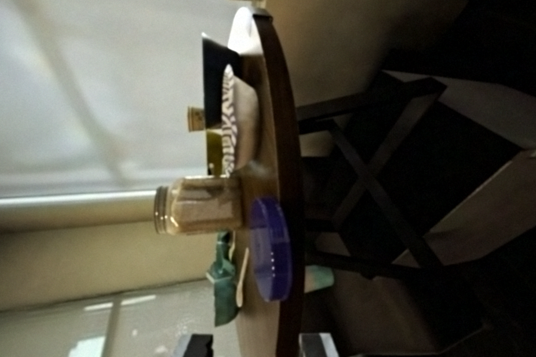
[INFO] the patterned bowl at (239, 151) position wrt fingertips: left: 0.025 meters / up: 0.097 meters / forward: 0.146 meters
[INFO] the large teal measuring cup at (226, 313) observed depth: 0.454 meters
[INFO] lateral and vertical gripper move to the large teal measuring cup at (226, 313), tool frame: left: 0.077 meters / down: 0.248 meters
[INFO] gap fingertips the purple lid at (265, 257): 0.075 meters
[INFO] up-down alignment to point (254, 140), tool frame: up: 0.110 meters
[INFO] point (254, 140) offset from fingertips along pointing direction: 0.155 meters
